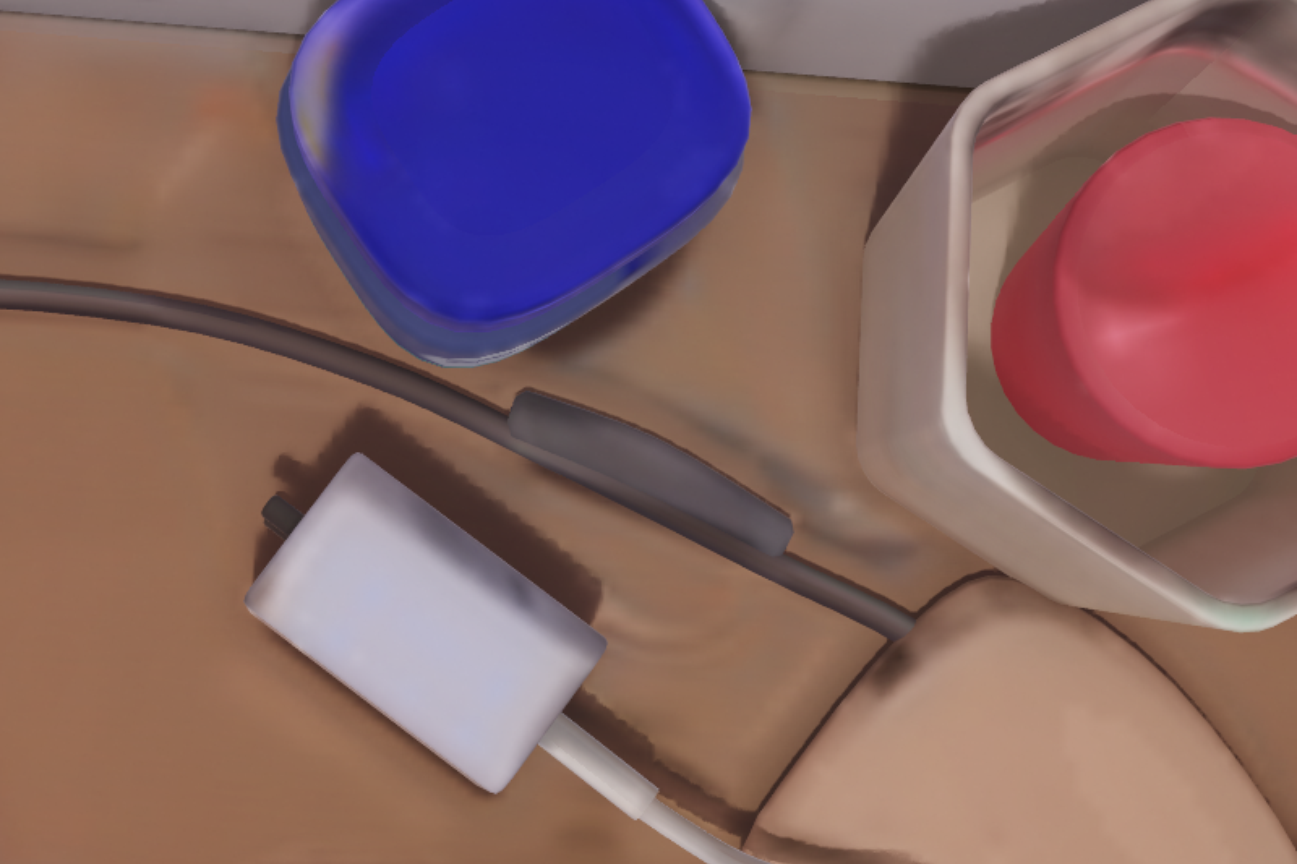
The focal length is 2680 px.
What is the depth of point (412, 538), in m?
0.386
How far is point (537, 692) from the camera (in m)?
0.384
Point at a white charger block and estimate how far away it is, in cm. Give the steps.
Pixel: (427, 582)
Edge pixels: (266, 503), (554, 721)
Size in pixels = sqrt((554 - 266)**2 + (721 - 503)**2) = 361 px
Real size ~ 5.3 cm
Distance from the camera = focal length * real size / size in pixels = 2680 * 5.3 / 361 = 39.3 cm
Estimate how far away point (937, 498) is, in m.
0.391
